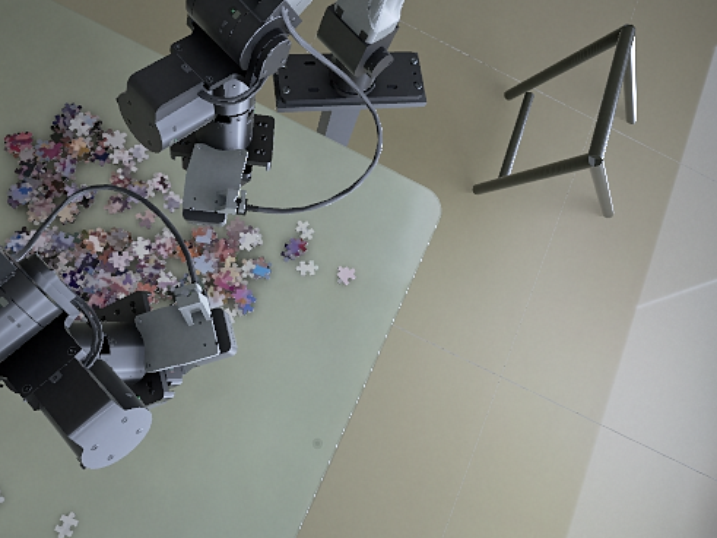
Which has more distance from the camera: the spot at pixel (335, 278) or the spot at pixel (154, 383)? the spot at pixel (335, 278)
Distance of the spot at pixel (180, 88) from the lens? 0.529 m
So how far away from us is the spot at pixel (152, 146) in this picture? 0.564 m
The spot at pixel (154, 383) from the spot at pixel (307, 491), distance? 0.268 m
